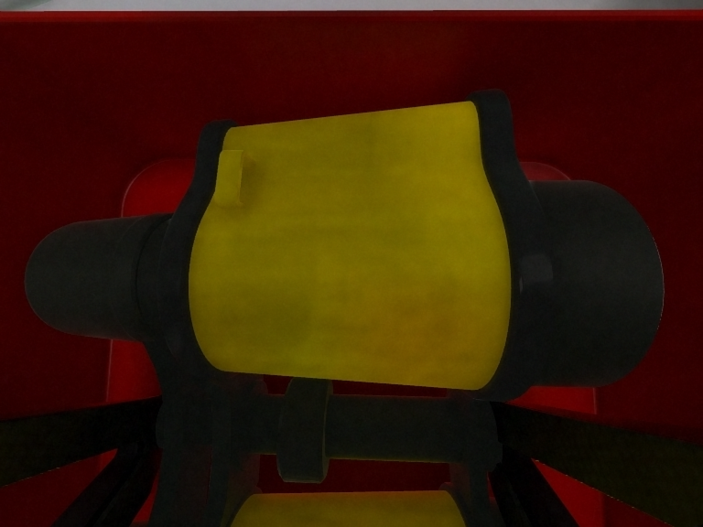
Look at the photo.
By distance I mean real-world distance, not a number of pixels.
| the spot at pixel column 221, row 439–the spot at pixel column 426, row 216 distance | 66 millimetres. |
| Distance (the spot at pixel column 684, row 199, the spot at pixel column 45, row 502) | 196 millimetres. |
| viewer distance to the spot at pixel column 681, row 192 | 72 millimetres. |
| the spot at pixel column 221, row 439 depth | 62 millimetres. |
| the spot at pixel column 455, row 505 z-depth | 65 millimetres. |
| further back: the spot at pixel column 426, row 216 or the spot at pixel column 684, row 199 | The spot at pixel column 684, row 199. |
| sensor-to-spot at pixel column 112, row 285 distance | 53 millimetres. |
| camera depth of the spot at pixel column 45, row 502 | 80 millimetres. |
